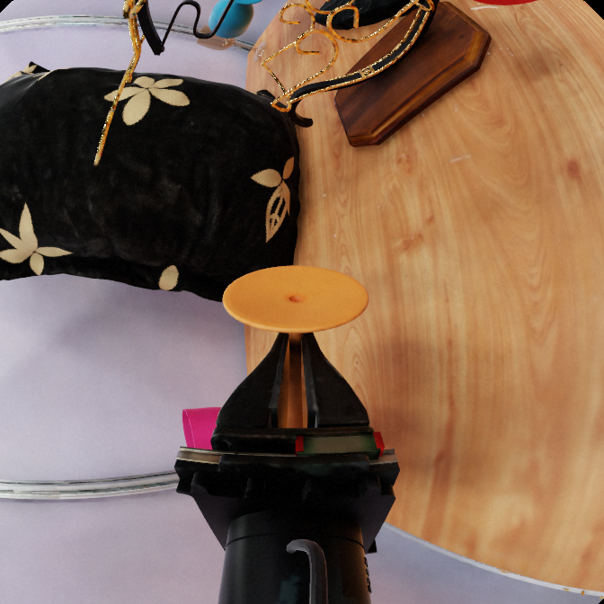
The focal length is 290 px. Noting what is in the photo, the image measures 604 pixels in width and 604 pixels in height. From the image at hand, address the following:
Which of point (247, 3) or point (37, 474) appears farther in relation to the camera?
point (37, 474)

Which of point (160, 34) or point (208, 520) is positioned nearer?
point (208, 520)

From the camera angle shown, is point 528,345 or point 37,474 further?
point 37,474

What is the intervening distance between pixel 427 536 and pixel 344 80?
50.8 cm

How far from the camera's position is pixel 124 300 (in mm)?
487

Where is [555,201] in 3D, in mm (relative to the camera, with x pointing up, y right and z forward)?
(75, 186, 147)

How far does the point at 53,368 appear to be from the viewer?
0.389 meters

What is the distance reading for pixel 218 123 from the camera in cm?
29.7

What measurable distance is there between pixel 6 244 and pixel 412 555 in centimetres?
70.3

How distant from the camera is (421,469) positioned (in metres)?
0.242

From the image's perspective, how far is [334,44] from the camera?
17.6 centimetres

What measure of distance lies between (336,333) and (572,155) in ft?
1.041

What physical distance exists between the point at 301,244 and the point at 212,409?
28.0 cm

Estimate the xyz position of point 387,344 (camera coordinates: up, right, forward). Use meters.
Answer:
(-0.044, 0.089, 0.290)

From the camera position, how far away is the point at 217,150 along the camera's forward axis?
0.991 ft

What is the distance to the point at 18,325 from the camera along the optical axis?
0.355 metres

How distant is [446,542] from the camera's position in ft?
0.653
